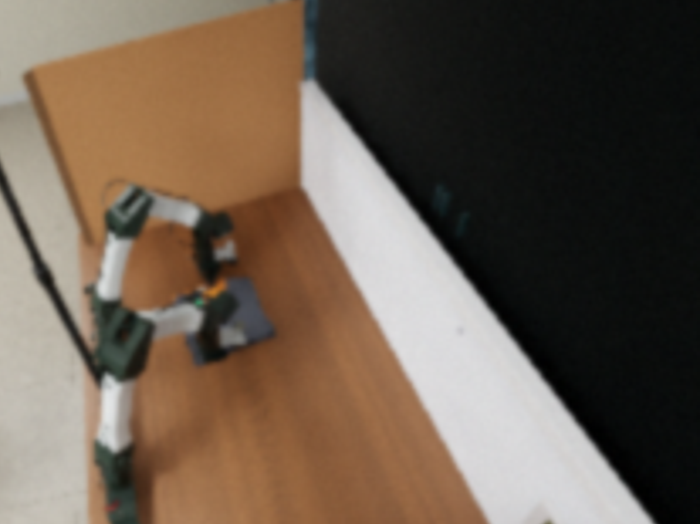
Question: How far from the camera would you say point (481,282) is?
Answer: 1.28 m

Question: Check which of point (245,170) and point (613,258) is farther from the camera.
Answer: Point (245,170)

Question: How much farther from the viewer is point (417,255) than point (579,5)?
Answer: 0.36 m

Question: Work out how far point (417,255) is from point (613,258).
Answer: 0.42 m

